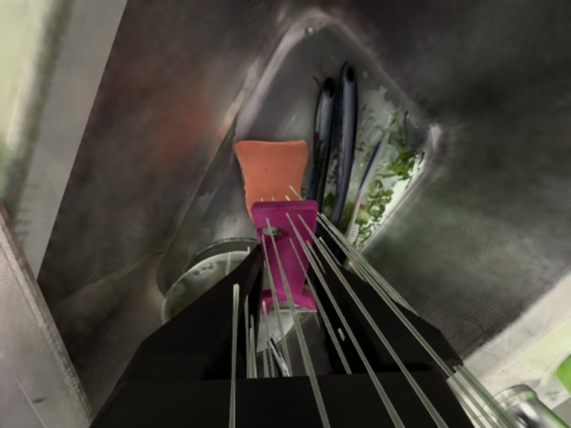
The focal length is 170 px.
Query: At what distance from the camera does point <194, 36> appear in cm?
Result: Its depth is about 8.1 cm.
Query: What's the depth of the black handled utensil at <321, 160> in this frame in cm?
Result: Maybe 20.8 cm.
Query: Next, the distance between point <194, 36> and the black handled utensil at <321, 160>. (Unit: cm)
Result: It's about 15.5 cm.
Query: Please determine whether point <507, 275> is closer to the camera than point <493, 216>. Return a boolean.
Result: True
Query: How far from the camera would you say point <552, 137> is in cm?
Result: Approximately 15.1 cm.
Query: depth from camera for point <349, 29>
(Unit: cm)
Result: It's 18.6 cm away.
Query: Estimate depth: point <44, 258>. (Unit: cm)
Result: 7.2 cm or so.
